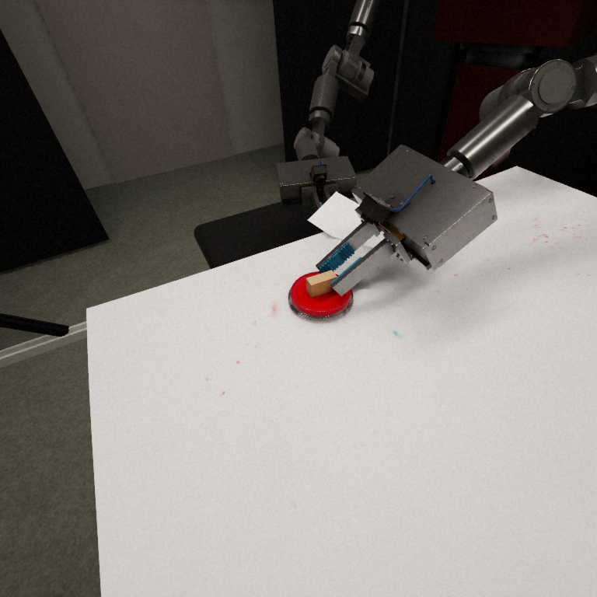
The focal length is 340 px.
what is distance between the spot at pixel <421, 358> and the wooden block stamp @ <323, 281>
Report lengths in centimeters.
13.8 centimeters

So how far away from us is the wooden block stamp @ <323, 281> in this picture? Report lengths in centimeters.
40.2 centimeters

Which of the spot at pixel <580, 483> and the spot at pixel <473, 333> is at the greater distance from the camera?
the spot at pixel <473, 333>

